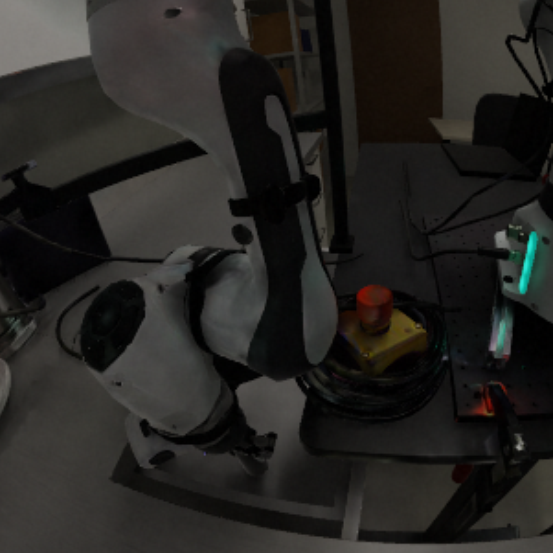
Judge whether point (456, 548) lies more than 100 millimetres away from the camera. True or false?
True
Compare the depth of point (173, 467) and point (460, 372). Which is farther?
Point (173, 467)
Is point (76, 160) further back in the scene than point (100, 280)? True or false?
True
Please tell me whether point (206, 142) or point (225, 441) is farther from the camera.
Point (225, 441)
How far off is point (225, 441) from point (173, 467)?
Approx. 272 millimetres
